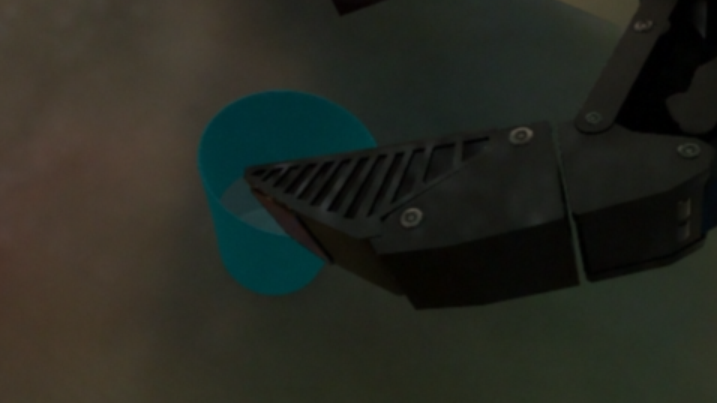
Along the camera's viewing axis, the spot at pixel (690, 41) is 12 centimetres out.
The depth of the spot at pixel (641, 87) is 11 centimetres.
Along the camera's viewing axis, the spot at pixel (369, 235) is 11 centimetres out.
The depth at the spot at pixel (368, 155) is 12 centimetres.
Taking depth into account, the spot at pixel (437, 155) and the spot at pixel (702, 119) are 5 centimetres apart.
The spot at pixel (702, 119) is at a depth of 10 centimetres.
